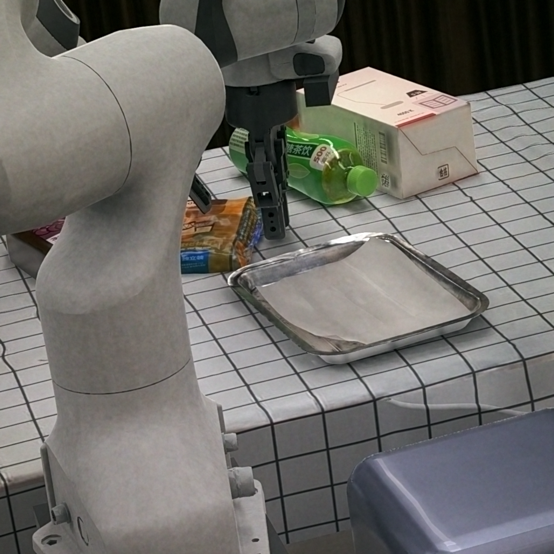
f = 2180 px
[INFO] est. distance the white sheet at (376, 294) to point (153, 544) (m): 0.57
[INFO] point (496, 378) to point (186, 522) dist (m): 0.44
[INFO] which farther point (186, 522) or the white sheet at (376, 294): white sheet at (376, 294)
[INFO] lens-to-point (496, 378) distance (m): 1.95
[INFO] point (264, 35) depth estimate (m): 2.06
